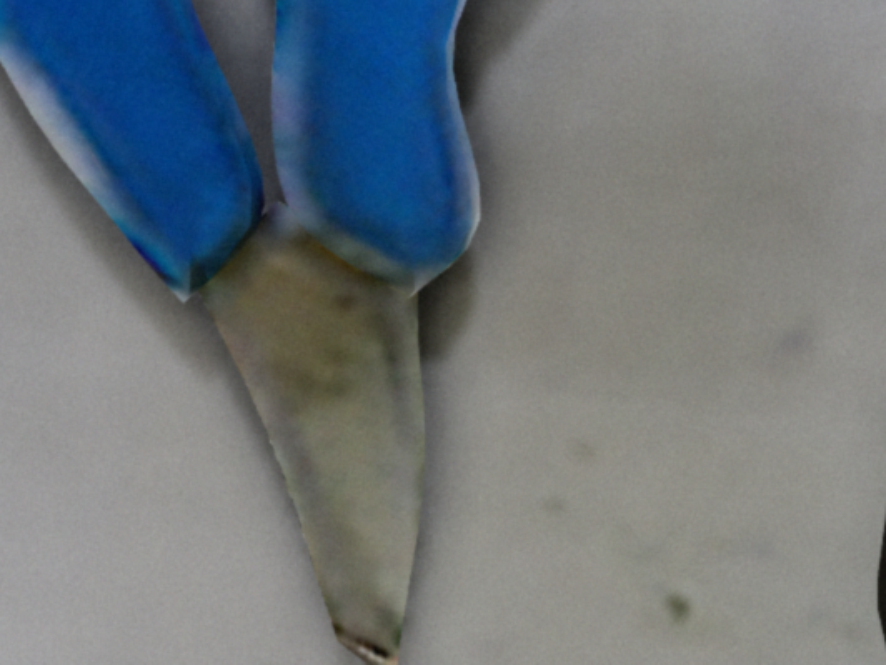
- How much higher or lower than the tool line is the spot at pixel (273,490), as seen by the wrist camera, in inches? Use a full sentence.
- On the wrist cam picture, the spot at pixel (273,490) is away from where the fingers aim, vertically, by 1.2 inches down.
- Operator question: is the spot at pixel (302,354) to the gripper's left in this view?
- Yes
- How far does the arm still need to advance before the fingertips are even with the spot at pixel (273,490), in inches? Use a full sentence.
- Ignoring sideways offset, the spot at pixel (273,490) is ahead of the fingertips along the tool axis by 1.9 inches.
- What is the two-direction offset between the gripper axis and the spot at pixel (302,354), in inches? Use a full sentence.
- The sideways and vertical offset from the gripper's axis to the spot at pixel (302,354) is 0.4 inches to the left and 0.5 inches down.
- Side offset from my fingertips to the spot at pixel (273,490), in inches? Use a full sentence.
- The left/right gap between the gripper fingers and the spot at pixel (273,490) measures 0.6 inches to the left.
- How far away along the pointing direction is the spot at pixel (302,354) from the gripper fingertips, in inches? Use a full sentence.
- The gripper's remaining advance to be level with the spot at pixel (302,354) is 1.7 inches.
